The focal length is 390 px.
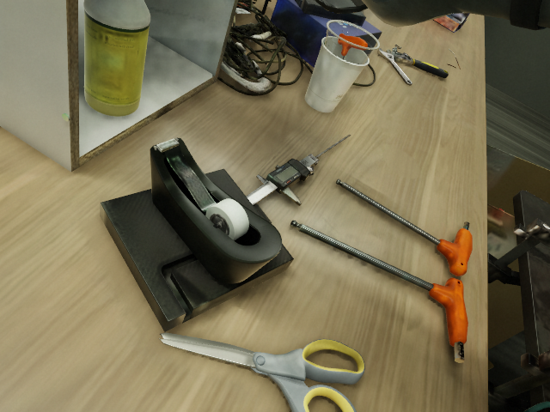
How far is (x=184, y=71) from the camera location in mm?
623

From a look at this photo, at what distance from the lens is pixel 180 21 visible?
2.025 feet

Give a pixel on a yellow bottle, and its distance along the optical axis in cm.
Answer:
[108, 64], 44.5 cm

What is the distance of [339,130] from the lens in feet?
2.293

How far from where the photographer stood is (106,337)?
34.0 centimetres

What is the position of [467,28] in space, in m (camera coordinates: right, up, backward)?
(0.750, 0.693, -1.529)

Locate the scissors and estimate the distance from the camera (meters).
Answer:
(284,366), 0.365 meters

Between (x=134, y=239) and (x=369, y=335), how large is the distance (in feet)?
0.893

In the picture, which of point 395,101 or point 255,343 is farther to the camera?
point 395,101

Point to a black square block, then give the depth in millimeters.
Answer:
(146, 254), 379 millimeters

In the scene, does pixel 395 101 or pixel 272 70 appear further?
pixel 395 101

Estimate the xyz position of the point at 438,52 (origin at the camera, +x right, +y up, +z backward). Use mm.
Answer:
(502, 470, -1201)

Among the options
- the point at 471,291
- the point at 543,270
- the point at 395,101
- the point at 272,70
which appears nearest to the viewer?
the point at 471,291

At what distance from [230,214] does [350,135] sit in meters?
0.390

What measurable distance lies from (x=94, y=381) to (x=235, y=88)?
0.495 metres

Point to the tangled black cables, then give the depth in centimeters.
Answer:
(232, 57), 70.3 centimeters

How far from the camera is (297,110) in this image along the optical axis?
696 mm

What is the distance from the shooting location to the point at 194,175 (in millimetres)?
399

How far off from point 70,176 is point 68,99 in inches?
3.90

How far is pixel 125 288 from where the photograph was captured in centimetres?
37.4

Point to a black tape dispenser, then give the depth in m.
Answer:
(229,255), 0.341 m

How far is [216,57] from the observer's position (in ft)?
2.055
